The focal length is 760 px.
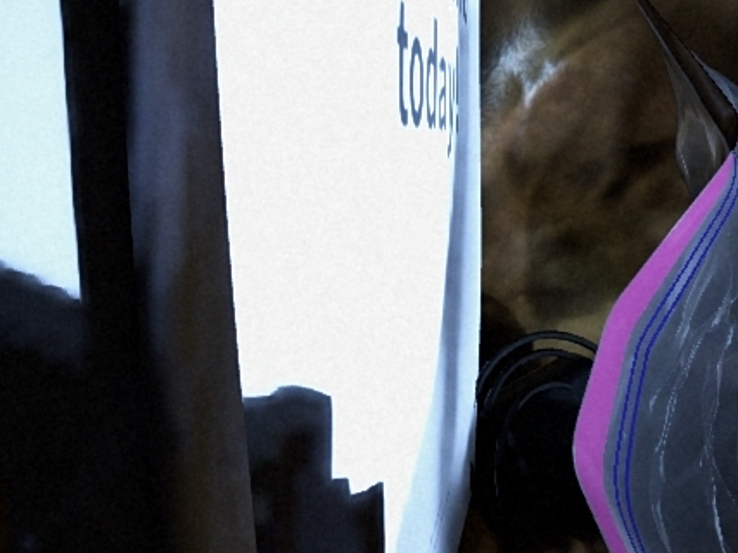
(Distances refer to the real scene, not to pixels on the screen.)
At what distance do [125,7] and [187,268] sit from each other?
0.078ft

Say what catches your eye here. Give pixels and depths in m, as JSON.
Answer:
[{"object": "clear plastic zip bag", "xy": [674, 474], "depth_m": 0.193}]

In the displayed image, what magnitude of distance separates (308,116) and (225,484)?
43 mm

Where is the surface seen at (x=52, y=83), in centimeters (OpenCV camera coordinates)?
(-2.8, -1.7, 6.6)

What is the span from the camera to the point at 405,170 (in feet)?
0.450

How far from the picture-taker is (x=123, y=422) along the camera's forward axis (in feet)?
0.237

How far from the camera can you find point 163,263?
6.8 cm

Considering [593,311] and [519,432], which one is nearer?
[519,432]

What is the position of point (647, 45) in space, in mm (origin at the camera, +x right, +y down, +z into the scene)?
(100, -84, 308)

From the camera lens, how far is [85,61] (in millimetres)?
67

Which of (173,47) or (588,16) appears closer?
(173,47)

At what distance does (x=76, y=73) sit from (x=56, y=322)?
2.3 centimetres

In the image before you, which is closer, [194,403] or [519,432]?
[194,403]

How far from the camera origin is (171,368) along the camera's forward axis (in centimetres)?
6.9

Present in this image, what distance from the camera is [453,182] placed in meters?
0.202

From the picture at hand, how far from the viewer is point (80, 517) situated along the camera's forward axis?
0.072 metres

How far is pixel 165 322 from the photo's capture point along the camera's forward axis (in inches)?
2.70

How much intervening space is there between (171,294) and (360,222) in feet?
0.147
